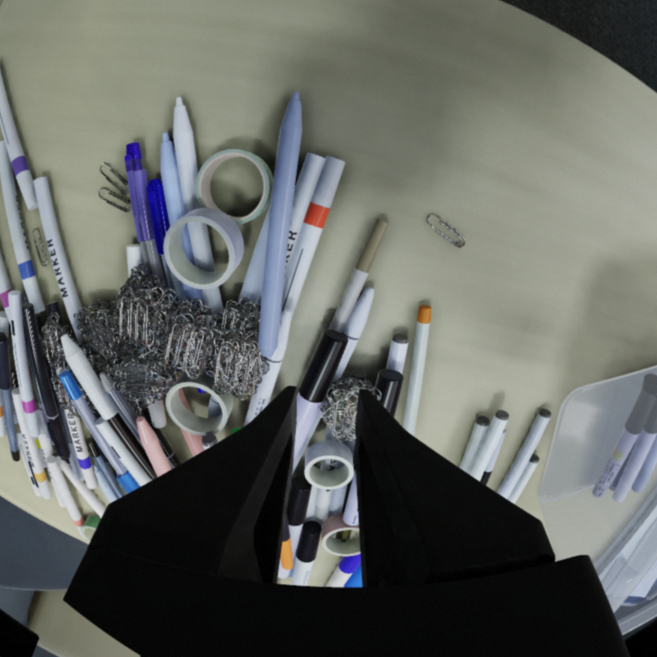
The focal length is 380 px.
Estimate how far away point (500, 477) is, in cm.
27.9
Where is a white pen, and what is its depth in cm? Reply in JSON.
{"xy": [187, 193], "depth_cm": 20.6}
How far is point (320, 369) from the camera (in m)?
0.22
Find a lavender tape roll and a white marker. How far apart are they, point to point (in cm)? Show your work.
Lavender tape roll: at (174, 244), depth: about 20.2 cm
White marker: at (10, 191), depth: about 20.3 cm
Gap in the image plane: about 15.6 cm
Depth gap = 20.3 - 20.2 = 0.1 cm
Distance = sqrt(gap in the image plane^2 + depth gap^2) = sqrt(15.6^2 + 0.1^2) = 15.6 cm
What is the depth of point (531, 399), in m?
0.26
